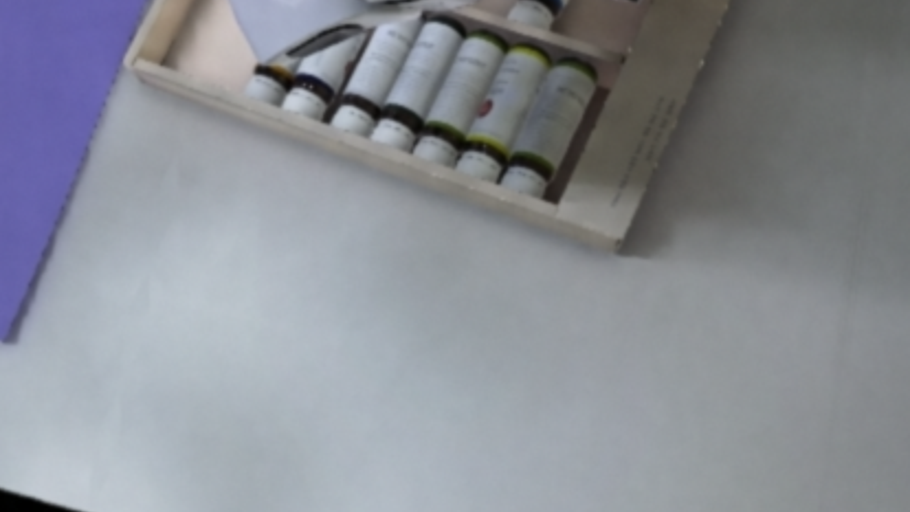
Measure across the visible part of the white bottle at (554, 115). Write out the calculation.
Physical span ≈ 6.3 cm
Endpoints: (531, 168), (581, 59)
Span in the image = √((581 − 531)² + (168 − 59)²) = 120 px
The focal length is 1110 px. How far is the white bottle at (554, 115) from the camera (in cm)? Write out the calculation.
Distance from the camera = focal length × physical span ÷ span in the image = 1110 × 6.3 ÷ 120 = 58.3 cm
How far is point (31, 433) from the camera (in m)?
0.594
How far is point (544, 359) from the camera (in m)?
0.550
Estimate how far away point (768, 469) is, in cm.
51.7
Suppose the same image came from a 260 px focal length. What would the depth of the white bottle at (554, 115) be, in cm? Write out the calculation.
Distance from the camera = focal length × physical span ÷ span in the image = 260 × 6.3 ÷ 120 = 13.7 cm
